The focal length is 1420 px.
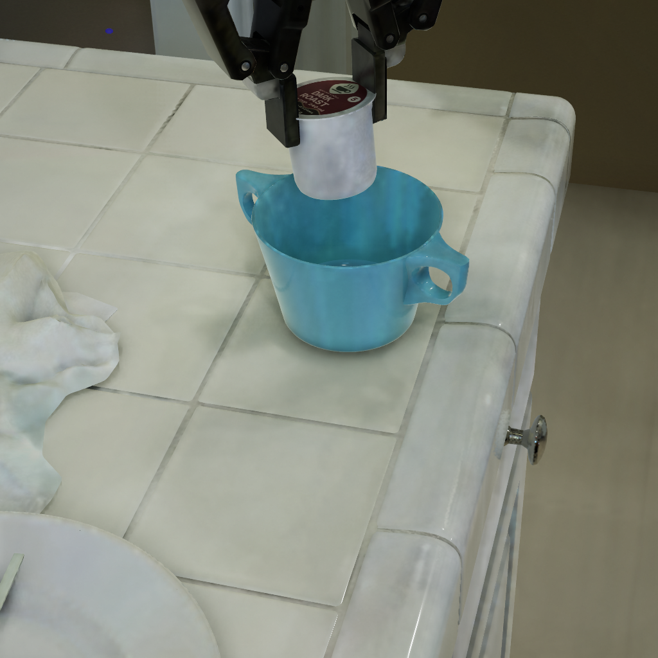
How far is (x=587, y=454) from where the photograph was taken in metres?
2.025

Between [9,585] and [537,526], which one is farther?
[537,526]

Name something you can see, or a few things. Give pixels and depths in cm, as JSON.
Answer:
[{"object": "coffee pod", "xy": [331, 170], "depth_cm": 67.4}, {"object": "stirrer", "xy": [11, 574], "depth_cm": 58.7}]

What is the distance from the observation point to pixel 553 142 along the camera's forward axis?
896mm

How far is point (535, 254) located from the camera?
2.650 feet

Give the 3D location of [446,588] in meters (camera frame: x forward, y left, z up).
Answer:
(0.609, -0.050, -0.111)

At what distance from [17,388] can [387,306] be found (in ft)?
0.618

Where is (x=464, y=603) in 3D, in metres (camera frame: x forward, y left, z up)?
(0.664, -0.063, -0.129)

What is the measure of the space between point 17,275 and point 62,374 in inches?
2.94

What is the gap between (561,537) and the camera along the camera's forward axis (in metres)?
1.898

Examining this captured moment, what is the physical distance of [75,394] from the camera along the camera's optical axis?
711 mm

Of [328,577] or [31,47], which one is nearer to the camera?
[328,577]

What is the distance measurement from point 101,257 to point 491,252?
22.1 centimetres

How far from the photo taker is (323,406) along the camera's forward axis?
69.9 centimetres

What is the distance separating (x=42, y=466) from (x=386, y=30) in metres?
0.259

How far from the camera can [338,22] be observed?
2.470 m

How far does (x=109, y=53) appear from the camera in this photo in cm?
100.2

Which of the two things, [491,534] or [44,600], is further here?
[491,534]
